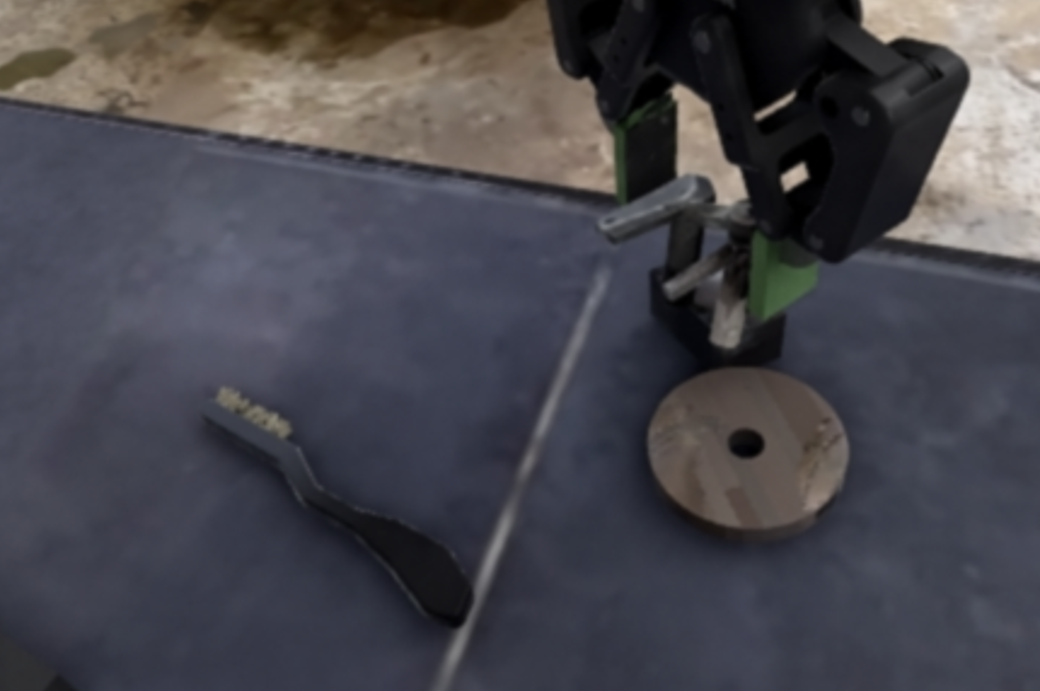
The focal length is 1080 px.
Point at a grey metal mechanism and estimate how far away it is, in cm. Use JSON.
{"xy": [680, 286], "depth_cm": 34.6}
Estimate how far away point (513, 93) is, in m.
0.79
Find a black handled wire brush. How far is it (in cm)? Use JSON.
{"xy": [422, 583], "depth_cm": 34.3}
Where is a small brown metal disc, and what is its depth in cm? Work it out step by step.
Pixel: (787, 496)
Edge pixels: (648, 455), (848, 455)
Size in pixels = 848 − 648 = 200 px
True size ≈ 6.4 cm
Distance from the camera = focal length × true size ÷ size in pixels = 1080 × 6.4 ÷ 200 = 34.6 cm
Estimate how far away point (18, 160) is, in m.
0.53
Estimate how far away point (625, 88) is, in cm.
33.3
